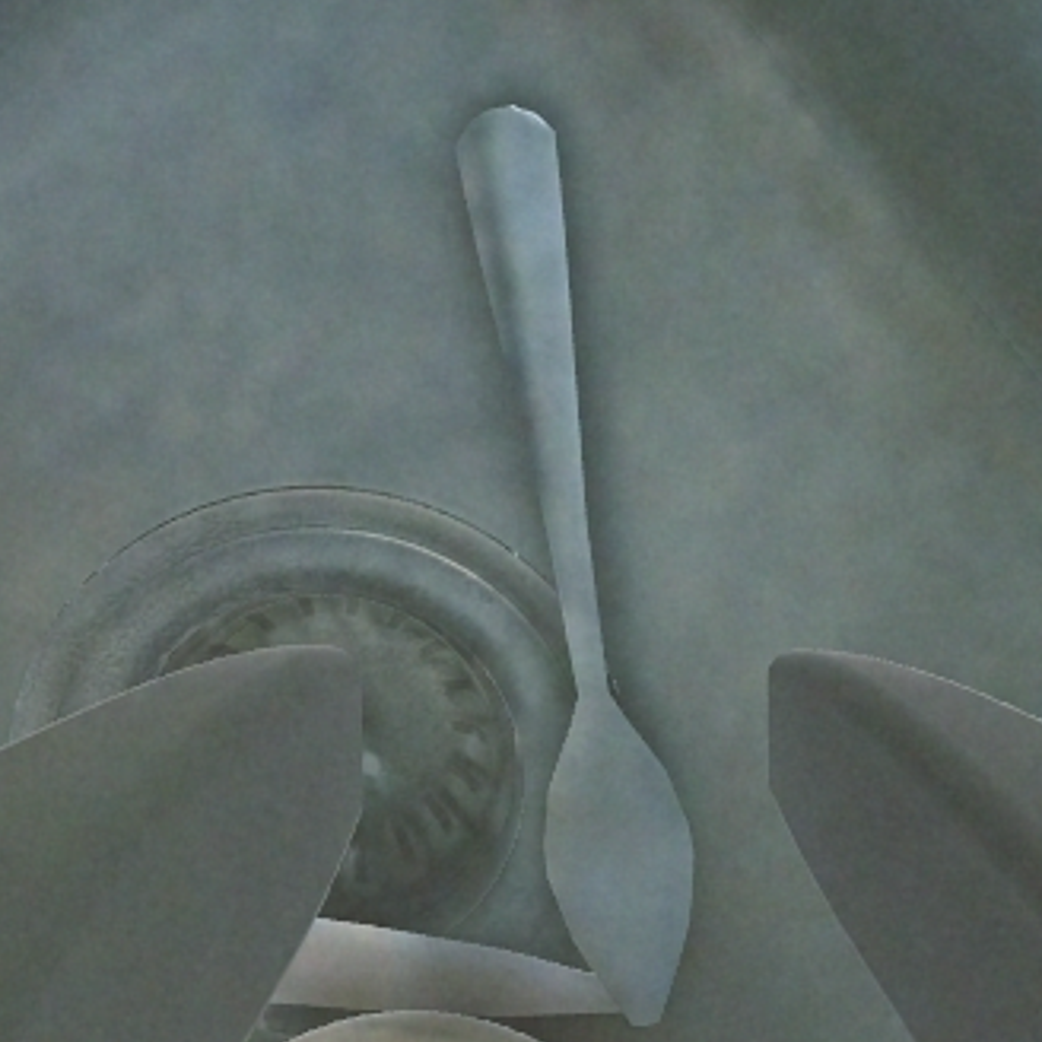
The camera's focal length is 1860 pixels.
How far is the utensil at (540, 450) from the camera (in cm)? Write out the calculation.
Physical size ≈ 19.3 cm
Edge pixels: (476, 118), (651, 1023)
Size in the image = √((651 − 476)² + (1023 − 118)²) = 922 px
Depth = focal length × physical size / size in the image = 1860 × 19.3 / 922 = 38.9 cm
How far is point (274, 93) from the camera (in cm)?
35.3
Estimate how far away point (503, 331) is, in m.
0.355
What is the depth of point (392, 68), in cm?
35.2
